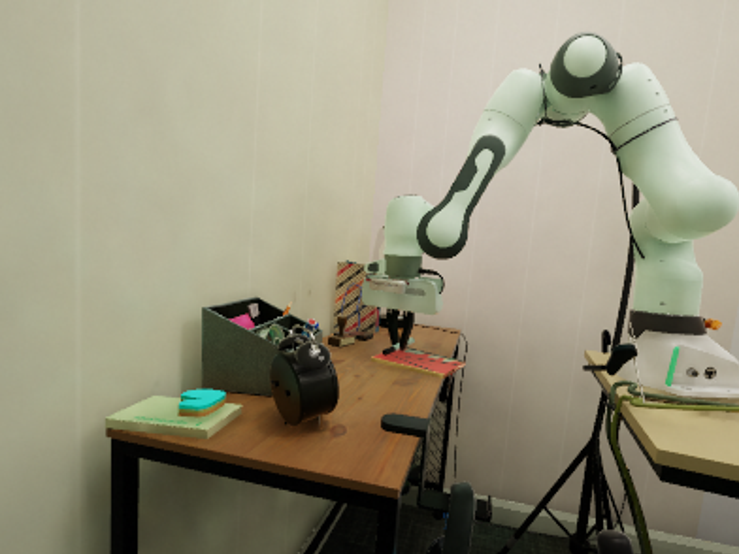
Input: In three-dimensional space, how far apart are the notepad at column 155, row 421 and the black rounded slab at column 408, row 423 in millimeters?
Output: 308
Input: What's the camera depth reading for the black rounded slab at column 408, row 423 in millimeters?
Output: 471
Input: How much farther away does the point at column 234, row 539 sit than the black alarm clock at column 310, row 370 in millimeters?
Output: 307
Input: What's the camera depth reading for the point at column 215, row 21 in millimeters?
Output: 633
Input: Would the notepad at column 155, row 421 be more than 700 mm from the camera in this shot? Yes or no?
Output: No
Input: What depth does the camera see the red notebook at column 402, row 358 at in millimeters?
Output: 798
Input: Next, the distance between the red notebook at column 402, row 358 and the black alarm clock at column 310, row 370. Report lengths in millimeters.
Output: 383
